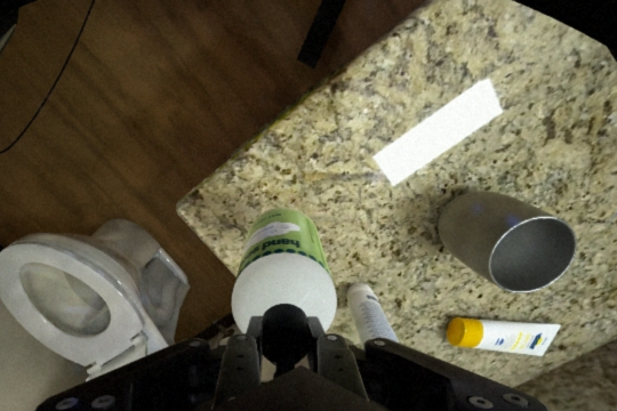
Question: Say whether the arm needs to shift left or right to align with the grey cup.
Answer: Right

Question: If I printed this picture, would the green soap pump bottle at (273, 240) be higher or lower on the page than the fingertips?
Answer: Higher

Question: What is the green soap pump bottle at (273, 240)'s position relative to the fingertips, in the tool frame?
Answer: 7 mm to the left, 52 mm up, 32 mm forward

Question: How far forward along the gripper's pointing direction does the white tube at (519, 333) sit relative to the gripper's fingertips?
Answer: About 252 mm

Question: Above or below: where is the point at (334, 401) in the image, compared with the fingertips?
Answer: Below

